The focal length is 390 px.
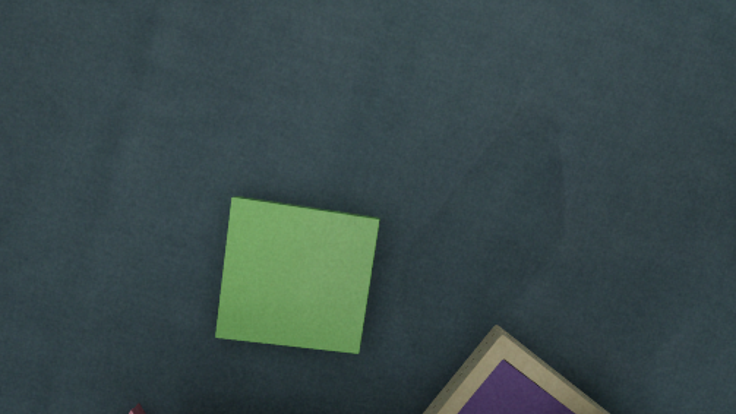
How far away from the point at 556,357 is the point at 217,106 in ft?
0.436

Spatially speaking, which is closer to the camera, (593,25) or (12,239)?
(593,25)

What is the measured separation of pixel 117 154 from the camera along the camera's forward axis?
0.127 metres

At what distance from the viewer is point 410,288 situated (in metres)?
0.123

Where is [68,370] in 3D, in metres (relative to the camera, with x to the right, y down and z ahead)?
(-0.086, 0.049, 0.137)

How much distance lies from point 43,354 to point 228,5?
117 mm

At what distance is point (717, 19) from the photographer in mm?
103

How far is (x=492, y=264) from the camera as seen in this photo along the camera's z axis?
0.120m

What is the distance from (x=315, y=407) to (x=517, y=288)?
0.076 m

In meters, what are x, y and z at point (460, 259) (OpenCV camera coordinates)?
(0.031, 0.017, 0.120)

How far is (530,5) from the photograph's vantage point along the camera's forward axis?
0.109 m

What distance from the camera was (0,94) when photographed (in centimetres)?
12.8

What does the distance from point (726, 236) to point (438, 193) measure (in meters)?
0.100

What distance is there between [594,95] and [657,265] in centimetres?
6.1

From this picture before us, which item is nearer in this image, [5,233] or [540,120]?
[540,120]

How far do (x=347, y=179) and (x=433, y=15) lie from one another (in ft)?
0.181

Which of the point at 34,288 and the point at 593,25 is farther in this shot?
the point at 34,288

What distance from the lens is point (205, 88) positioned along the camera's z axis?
0.122 m

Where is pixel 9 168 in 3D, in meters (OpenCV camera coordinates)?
(-0.097, -0.011, 0.131)

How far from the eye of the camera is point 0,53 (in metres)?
0.127

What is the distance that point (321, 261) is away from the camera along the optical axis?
0.121 m
